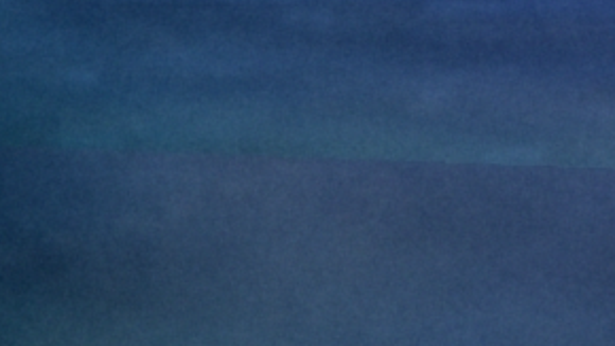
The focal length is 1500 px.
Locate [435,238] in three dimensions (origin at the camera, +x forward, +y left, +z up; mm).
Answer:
(104, -9, -5)

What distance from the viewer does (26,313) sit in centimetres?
11.6

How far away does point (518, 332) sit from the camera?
4.48 inches

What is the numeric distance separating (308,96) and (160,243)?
1.9cm

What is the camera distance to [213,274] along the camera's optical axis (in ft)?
0.36

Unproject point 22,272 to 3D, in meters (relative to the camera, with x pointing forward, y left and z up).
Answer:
(0.112, 0.021, -0.007)

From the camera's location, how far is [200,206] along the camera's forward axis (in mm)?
103

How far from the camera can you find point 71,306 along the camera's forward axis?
4.54 inches

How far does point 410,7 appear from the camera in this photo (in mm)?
90

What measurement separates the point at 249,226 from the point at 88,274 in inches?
0.56

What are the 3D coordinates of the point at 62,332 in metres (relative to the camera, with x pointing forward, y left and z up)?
(0.119, 0.019, -0.012)

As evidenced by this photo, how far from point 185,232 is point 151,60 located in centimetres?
1.7

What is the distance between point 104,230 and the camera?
10.6 cm

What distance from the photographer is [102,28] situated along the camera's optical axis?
3.64 inches

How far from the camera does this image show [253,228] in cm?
10.5
